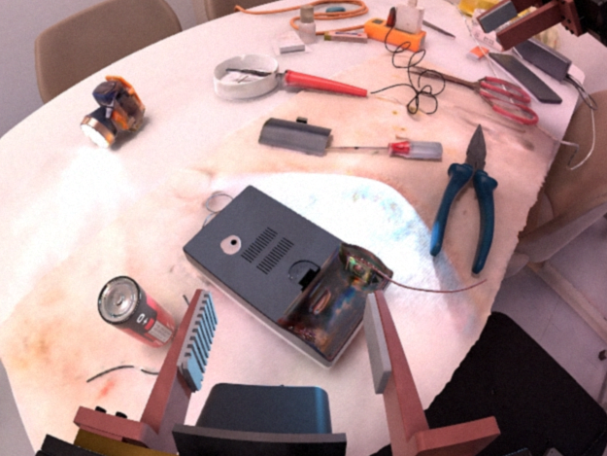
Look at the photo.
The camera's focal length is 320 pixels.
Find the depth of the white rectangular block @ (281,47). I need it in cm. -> 43.3 centimeters.
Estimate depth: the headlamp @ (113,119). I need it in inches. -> 12.0 inches.
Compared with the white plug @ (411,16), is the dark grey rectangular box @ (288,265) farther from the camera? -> No.
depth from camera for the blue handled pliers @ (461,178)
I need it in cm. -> 26.4 centimeters.
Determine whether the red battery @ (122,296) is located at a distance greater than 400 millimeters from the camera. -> No.
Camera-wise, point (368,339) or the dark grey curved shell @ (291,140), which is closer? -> Point (368,339).
